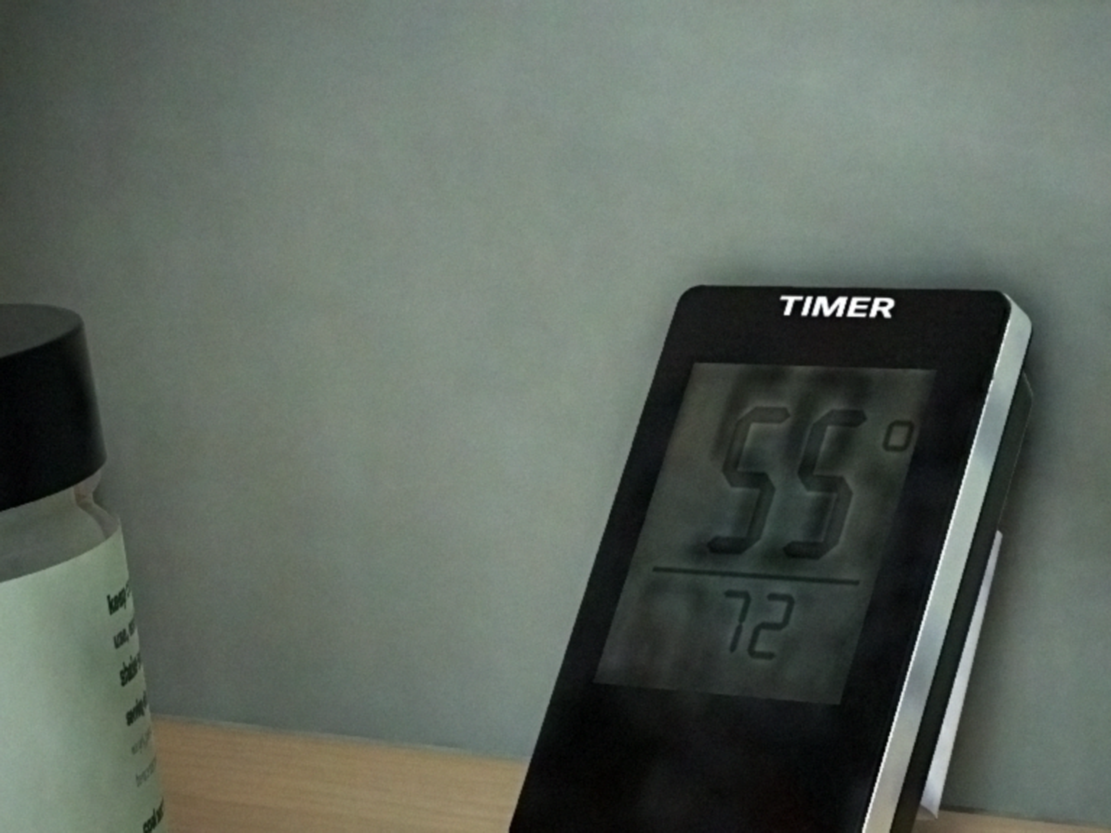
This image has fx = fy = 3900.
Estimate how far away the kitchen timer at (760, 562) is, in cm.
58.1
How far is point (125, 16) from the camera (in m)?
0.667
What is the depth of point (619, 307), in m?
0.620
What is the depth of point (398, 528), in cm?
66.0
